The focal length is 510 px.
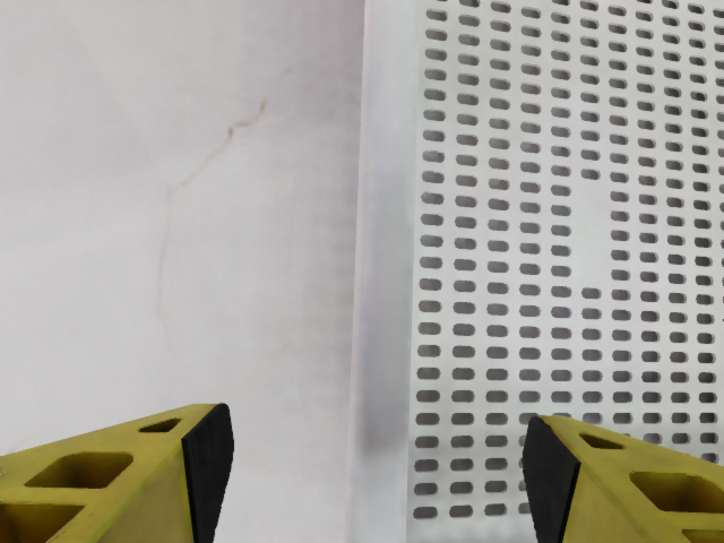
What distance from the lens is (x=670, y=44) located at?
0.858 ft

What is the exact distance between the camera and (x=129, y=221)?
20.2 cm

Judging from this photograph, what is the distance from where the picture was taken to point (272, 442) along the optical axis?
0.207m

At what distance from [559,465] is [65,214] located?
19.5cm

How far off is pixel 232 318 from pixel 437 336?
0.086 metres

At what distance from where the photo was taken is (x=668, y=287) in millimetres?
248

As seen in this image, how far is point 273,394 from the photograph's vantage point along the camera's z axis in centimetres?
20.9

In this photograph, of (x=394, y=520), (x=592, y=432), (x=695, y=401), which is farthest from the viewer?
(x=695, y=401)

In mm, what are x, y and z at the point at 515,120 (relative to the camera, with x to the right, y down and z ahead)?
(71, -70, 238)

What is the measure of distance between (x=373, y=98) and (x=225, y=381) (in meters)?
0.135

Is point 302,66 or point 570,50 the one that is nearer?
point 302,66

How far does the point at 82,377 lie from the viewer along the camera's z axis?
19.4 centimetres

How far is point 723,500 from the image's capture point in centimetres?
6.5

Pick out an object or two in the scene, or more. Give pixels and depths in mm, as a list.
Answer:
- white basket (394,474): 109 mm

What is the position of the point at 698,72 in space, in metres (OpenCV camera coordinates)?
(0.174, -0.103, 0.264)

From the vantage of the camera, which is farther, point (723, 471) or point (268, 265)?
point (268, 265)

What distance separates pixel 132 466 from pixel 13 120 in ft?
0.606

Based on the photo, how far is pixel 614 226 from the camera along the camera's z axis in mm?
244
